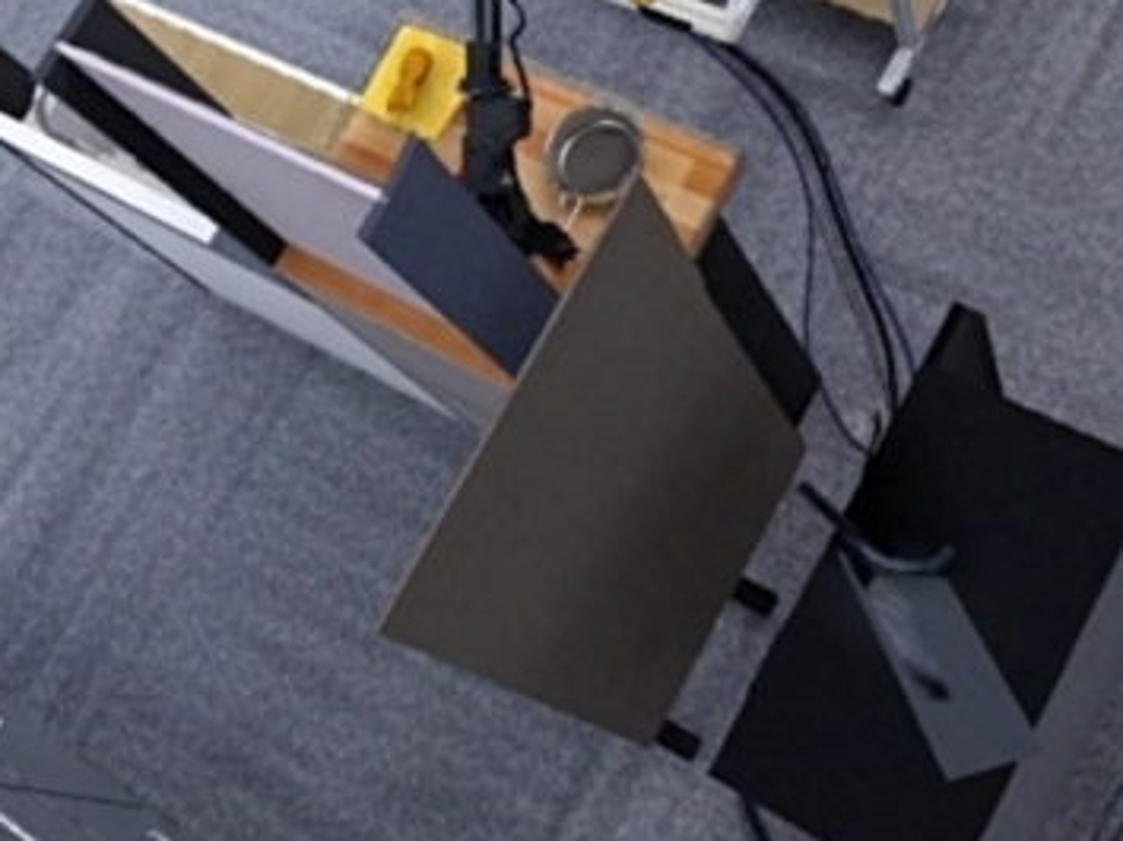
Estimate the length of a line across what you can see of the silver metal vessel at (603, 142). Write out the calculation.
True span ≈ 9.8 cm
Edges: (558, 188), (630, 116)
Apparent span = √((630 - 558)² + (188 - 116)²) = 102 px
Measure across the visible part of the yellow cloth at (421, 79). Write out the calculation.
True span ≈ 10.6 cm
Edges: (396, 129), (442, 38)
Apparent span = √((442 - 396)² + (129 - 38)²) = 102 px
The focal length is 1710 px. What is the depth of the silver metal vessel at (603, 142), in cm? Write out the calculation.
Depth = focal length · true span / apparent span = 1710 · 9.8 / 102 = 164.3 cm
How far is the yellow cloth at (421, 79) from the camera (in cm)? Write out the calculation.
Depth = focal length · true span / apparent span = 1710 · 10.6 / 102 = 177.7 cm
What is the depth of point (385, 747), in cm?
212.4
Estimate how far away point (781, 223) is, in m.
2.220
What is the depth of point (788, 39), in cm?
231.6
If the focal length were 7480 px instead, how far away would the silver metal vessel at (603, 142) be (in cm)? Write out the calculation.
Depth = focal length · true span / apparent span = 7480 · 9.8 / 102 = 718.7 cm
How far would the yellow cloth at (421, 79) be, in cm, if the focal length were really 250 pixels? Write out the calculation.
Depth = focal length · true span / apparent span = 250 · 10.6 / 102 = 26.0 cm
